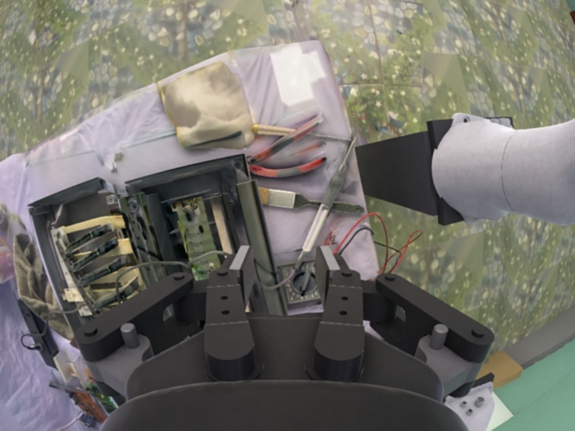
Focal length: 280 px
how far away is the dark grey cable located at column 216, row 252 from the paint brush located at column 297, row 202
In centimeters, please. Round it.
14

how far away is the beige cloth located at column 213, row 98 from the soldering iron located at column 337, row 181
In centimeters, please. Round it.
21

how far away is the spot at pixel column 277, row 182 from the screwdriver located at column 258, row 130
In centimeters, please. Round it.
8

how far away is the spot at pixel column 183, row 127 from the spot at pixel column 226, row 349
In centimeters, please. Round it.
36

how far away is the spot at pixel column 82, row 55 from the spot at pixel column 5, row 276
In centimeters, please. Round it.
104

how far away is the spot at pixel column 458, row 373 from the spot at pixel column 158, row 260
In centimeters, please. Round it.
36

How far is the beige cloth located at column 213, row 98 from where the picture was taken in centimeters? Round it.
35

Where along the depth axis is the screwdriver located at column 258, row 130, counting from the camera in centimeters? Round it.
36

